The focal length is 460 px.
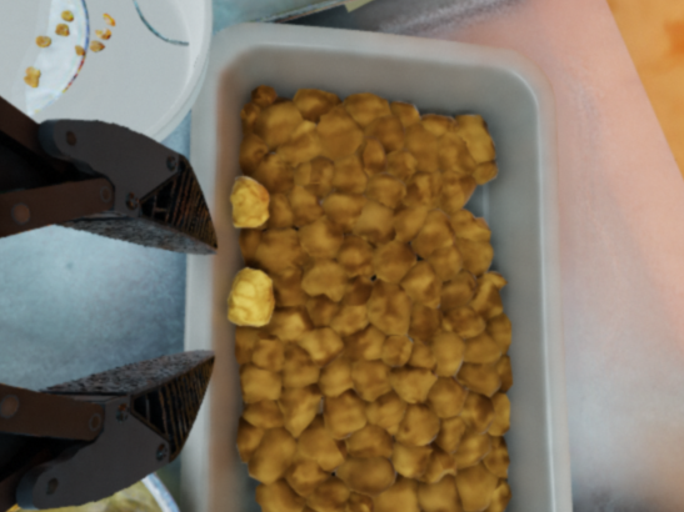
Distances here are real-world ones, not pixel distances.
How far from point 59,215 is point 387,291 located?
19.1 centimetres

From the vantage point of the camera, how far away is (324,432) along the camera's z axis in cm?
26.3

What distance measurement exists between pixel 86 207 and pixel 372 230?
18.0 cm

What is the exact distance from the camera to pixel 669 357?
30.6 cm

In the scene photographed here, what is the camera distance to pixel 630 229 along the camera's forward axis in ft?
1.020

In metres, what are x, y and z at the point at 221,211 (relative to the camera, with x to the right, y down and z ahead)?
(-0.063, -0.024, 0.251)

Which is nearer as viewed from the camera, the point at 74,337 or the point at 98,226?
the point at 98,226

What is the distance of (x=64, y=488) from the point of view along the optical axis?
4.14 inches

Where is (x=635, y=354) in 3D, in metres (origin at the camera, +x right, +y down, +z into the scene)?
(0.204, 0.068, 0.304)

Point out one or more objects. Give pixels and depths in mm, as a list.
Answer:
- white crescent (63, 65): 249 mm

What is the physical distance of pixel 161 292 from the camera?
0.922 feet

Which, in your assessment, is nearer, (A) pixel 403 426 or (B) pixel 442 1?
(A) pixel 403 426

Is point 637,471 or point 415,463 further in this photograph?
point 637,471

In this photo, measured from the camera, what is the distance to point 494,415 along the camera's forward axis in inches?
10.74

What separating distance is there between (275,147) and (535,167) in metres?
0.154

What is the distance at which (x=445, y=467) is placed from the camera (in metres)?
0.263

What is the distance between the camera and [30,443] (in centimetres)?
11.2

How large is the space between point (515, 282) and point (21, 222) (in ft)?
0.809
